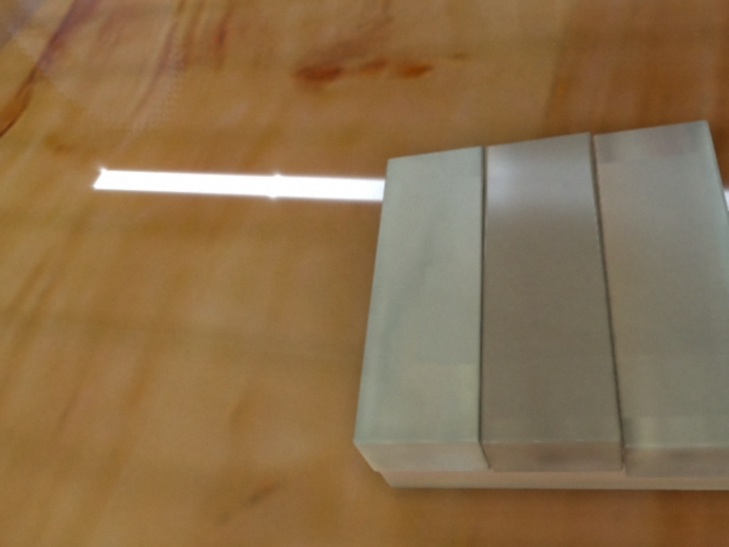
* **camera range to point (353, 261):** 20.4cm
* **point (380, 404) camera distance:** 14.1cm
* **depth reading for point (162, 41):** 30.7cm
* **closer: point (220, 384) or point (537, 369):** Point (537, 369)
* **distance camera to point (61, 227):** 25.2cm
